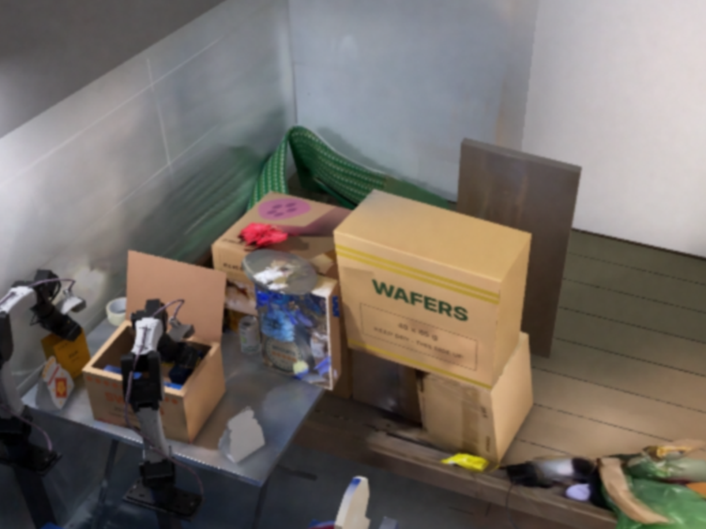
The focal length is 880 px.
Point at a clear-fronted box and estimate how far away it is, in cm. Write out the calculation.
Location: (297, 349)
Edges: (260, 334), (339, 332)
Size in pixels = √((339 - 260)² + (334 - 332)²) = 79 px
Actual size ≈ 26.0 cm
Distance from the camera = focal length × actual size / size in pixels = 880 × 26.0 / 79 = 289.6 cm
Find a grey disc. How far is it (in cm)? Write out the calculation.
Location: (303, 276)
Edges: (241, 266), (317, 278)
Size in pixels = √((317 - 241)² + (278 - 266)²) = 77 px
Actual size ≈ 23.8 cm
Distance from the camera = focal length × actual size / size in pixels = 880 × 23.8 / 77 = 272.0 cm
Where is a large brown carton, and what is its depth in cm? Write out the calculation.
Location: (434, 315)
Edges: (338, 263), (521, 315)
Size in pixels = √((521 - 338)² + (315 - 263)²) = 190 px
Actual size ≈ 56.0 cm
Distance from the camera = focal length × actual size / size in pixels = 880 × 56.0 / 190 = 259.4 cm
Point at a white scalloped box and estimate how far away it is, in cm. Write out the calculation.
Location: (240, 428)
Edges: (219, 449), (258, 424)
Size in pixels = √((258 - 219)² + (449 - 424)²) = 46 px
Actual size ≈ 13.8 cm
Distance from the camera = focal length × actual size / size in pixels = 880 × 13.8 / 46 = 264.0 cm
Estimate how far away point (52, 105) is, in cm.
253.9
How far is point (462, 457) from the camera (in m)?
2.846
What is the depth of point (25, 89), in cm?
242.3
